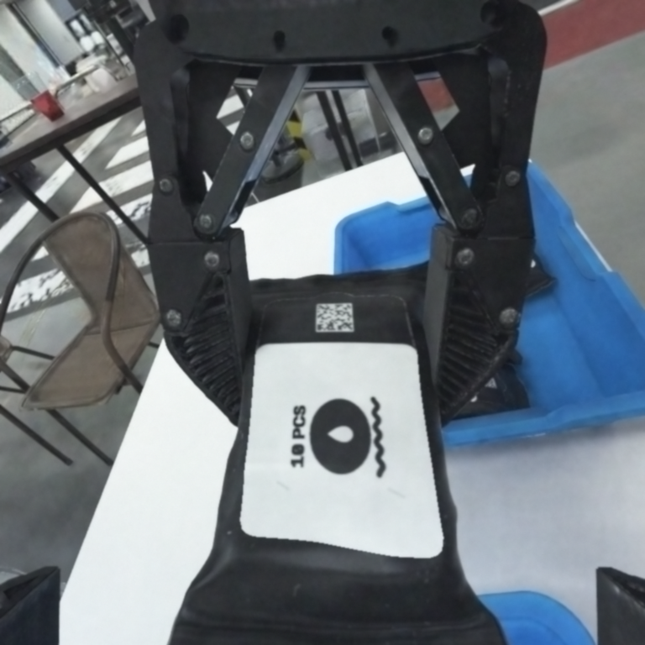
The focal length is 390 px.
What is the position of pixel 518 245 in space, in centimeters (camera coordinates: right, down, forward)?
(5.7, -2.2, 11.2)

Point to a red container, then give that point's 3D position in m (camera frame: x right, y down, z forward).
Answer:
(34, 94), at (-0.983, -0.777, 1.318)

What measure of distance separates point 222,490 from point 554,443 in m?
0.30

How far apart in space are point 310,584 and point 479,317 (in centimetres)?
9.2

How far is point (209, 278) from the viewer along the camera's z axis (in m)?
0.12

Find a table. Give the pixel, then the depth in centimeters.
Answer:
(44, 139), 127.2 centimeters

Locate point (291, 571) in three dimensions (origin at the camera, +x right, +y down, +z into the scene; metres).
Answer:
(-0.009, 0.070, 0.109)

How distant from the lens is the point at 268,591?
0.11 meters

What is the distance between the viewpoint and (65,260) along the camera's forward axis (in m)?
1.39

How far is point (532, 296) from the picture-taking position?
41.0cm

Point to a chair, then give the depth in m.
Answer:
(88, 238), 1.321 m

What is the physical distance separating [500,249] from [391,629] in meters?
0.11

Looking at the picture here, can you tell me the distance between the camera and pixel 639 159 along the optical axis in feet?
4.95

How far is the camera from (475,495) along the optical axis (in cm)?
31.5

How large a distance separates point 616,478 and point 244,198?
1.082 feet

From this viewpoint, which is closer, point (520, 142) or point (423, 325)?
point (520, 142)

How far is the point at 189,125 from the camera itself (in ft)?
0.38

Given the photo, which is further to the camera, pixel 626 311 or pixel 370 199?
pixel 370 199

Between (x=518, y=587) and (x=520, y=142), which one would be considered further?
(x=518, y=587)

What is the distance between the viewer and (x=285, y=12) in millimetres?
82
